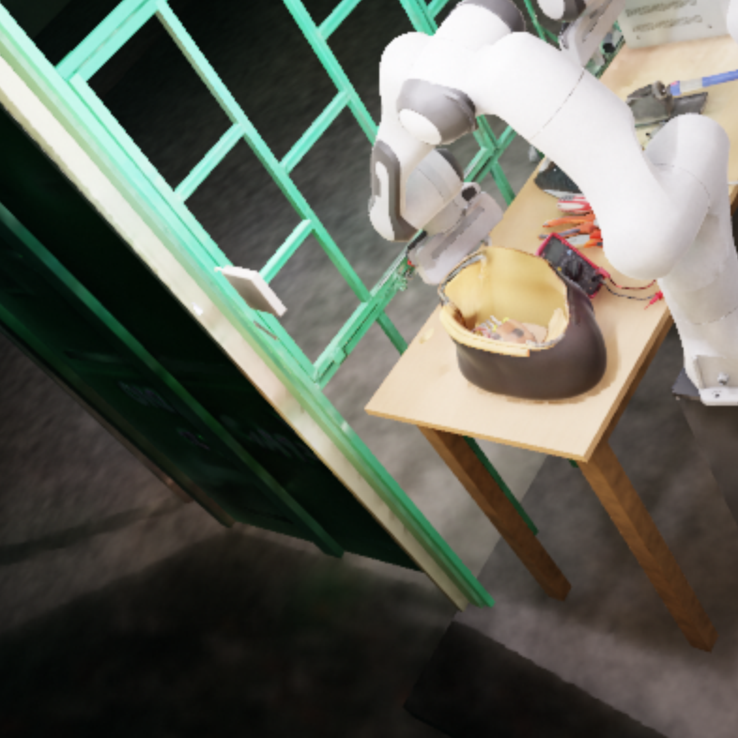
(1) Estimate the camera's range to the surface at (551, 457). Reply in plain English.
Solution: 2.58 m.
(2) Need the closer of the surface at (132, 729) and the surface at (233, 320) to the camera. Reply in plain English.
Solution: The surface at (233, 320) is in front.
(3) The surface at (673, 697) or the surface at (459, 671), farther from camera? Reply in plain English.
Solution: That would be the surface at (459, 671).
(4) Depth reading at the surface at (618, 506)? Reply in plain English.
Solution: 1.67 m from the camera.
